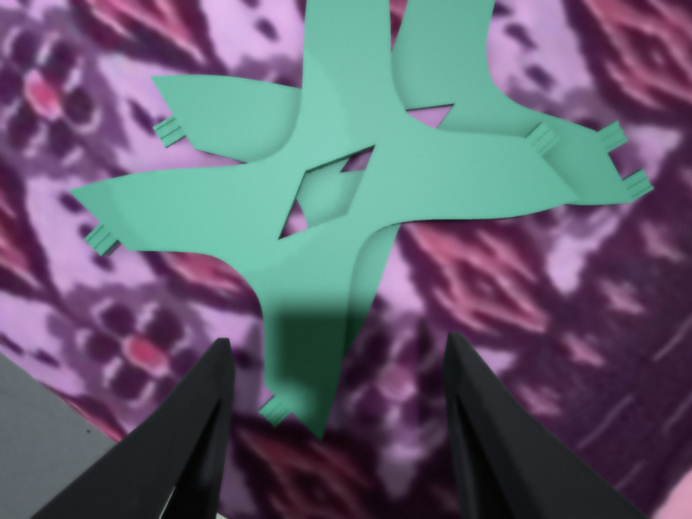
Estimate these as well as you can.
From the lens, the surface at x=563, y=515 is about 7 centimeters away.
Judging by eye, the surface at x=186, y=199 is 18 centimeters from the camera.
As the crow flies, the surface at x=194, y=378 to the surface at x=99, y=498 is 4 centimeters.
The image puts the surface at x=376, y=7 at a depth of 17 centimeters.
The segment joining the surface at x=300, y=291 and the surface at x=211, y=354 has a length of 6 centimeters.
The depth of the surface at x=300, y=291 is 18 centimeters.
